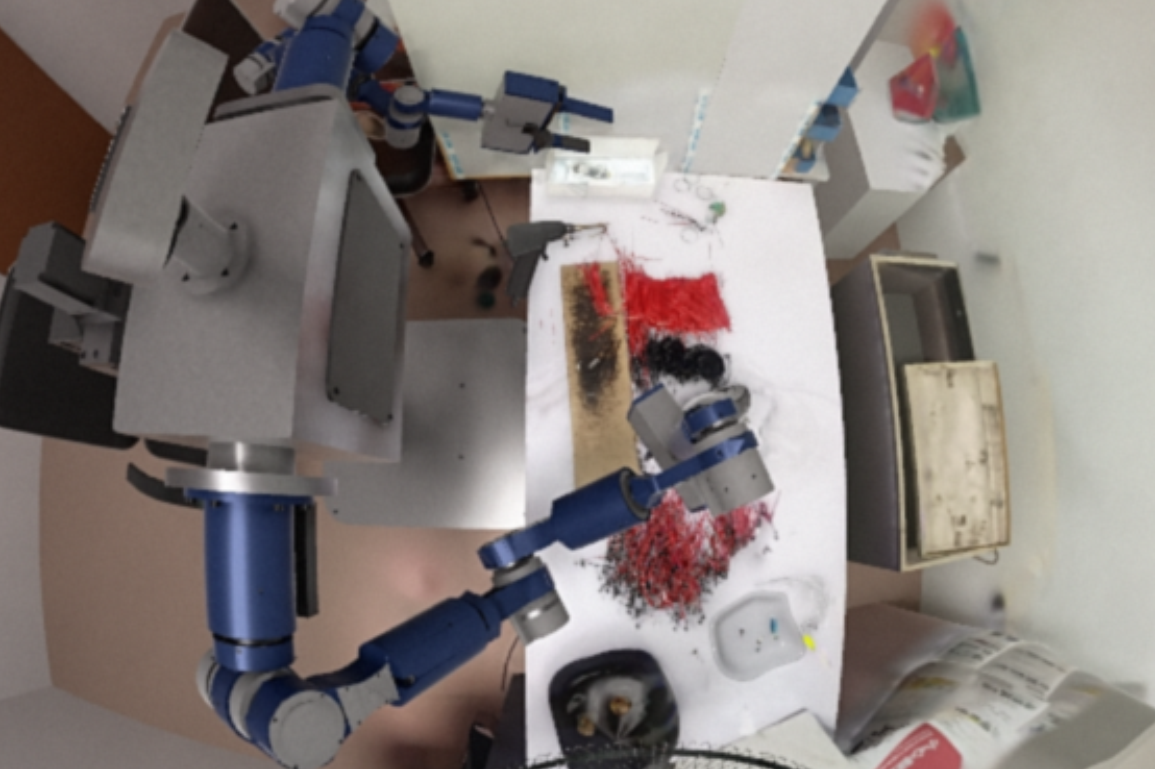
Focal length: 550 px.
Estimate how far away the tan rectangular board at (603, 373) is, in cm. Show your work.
Actual span: about 11.3 cm
Opposite edges: (567, 376), (631, 371)
Apparent span = sqrt((631 - 567)^2 + (376 - 371)^2) = 64 px
Distance from the camera = focal length * actual span / apparent span = 550 * 11.3 / 64 = 97.1 cm
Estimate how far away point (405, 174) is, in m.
1.366
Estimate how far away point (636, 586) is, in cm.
86.6
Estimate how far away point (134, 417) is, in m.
0.341
